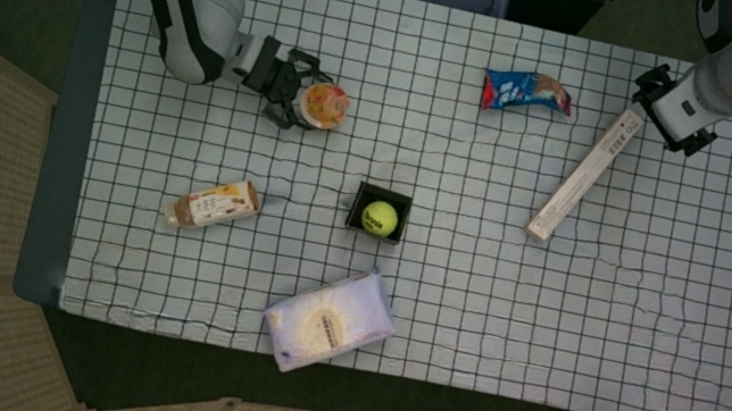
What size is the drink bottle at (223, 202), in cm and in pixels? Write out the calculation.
True span ~ 15.3 cm
Endpoints: (176, 214), (256, 195)
Span in pixels = sqrt((256 - 176)**2 + (214 - 195)**2) = 82 px
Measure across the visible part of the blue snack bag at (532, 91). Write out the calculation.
True span ~ 17.3 cm
Endpoints: (486, 88), (570, 95)
Span in pixels = sqrt((570 - 486)**2 + (95 - 88)**2) = 84 px
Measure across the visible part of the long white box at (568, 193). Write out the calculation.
True span ~ 31.9 cm
Endpoints: (532, 236), (635, 114)
Span in pixels = sqrt((635 - 532)**2 + (236 - 114)**2) = 160 px
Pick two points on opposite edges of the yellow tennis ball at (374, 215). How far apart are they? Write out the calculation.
True span ~ 6.5 cm
Endpoints: (363, 212), (396, 223)
Span in pixels = sqrt((396 - 363)**2 + (223 - 212)**2) = 35 px
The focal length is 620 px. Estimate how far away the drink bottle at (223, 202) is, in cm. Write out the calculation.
Depth = focal length * true span / span in pixels = 620 * 15.3 / 82 = 115.7 cm
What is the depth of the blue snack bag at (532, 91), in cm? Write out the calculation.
Depth = focal length * true span / span in pixels = 620 * 17.3 / 84 = 127.7 cm
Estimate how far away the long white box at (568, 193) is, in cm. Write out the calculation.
Depth = focal length * true span / span in pixels = 620 * 31.9 / 160 = 123.6 cm
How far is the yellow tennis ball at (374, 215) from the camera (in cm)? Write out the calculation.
Depth = focal length * true span / span in pixels = 620 * 6.5 / 35 = 115.1 cm
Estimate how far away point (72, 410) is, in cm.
177.9
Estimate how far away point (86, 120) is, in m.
1.213
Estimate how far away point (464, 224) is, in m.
1.239
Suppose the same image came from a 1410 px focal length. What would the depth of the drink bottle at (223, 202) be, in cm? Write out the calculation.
Depth = focal length * true span / span in pixels = 1410 * 15.3 / 82 = 263.1 cm
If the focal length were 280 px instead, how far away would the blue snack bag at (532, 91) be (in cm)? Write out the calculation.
Depth = focal length * true span / span in pixels = 280 * 17.3 / 84 = 57.7 cm
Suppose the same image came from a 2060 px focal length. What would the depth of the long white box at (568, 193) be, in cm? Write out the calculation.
Depth = focal length * true span / span in pixels = 2060 * 31.9 / 160 = 410.7 cm
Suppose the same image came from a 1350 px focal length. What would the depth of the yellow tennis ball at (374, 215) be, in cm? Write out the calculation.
Depth = focal length * true span / span in pixels = 1350 * 6.5 / 35 = 250.7 cm
